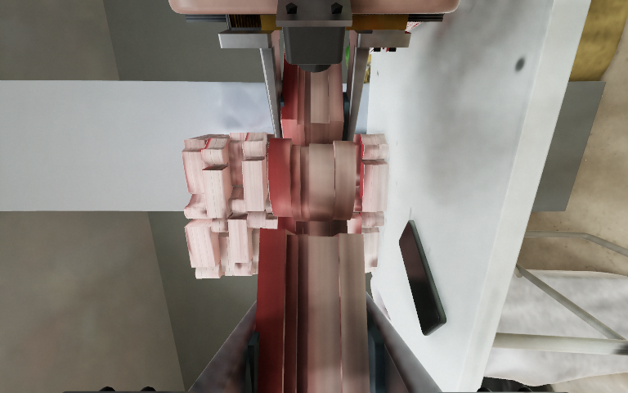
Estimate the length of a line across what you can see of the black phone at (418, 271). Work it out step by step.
Physical size ≈ 16.1 cm
Opposite edges: (405, 225), (435, 330)
Size in the image = sqrt((435 - 405)^2 + (330 - 225)^2) = 109 px
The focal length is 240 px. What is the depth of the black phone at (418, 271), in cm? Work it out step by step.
Distance from the camera = focal length * physical size / size in the image = 240 * 16.1 / 109 = 35.4 cm
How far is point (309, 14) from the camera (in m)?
0.09
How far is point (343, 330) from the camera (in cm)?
8.3
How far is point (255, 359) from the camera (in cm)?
7.7
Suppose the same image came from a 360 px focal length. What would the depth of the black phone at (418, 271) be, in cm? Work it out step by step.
Distance from the camera = focal length * physical size / size in the image = 360 * 16.1 / 109 = 53.2 cm
